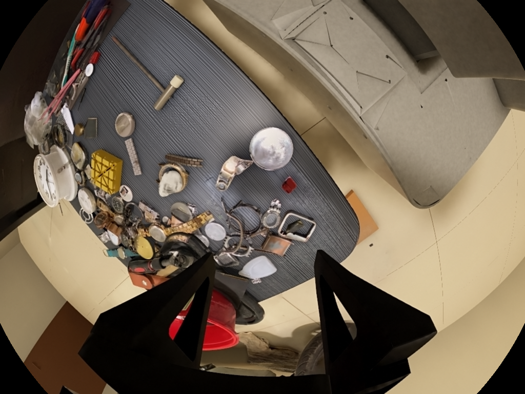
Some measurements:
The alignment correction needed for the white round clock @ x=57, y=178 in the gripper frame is 0.350 metres left and 0.018 metres up.
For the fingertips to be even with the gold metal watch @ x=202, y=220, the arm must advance 0.122 metres.
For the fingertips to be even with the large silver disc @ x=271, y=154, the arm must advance 0.118 metres.
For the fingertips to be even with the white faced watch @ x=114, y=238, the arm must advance 0.119 metres.
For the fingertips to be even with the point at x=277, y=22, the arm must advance 0.142 metres.
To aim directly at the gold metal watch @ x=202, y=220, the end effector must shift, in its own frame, down.
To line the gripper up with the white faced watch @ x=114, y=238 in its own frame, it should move 0.257 metres left and 0.100 metres down.
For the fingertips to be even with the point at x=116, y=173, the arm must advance 0.124 metres.
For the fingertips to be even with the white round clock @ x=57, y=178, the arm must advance 0.107 metres.
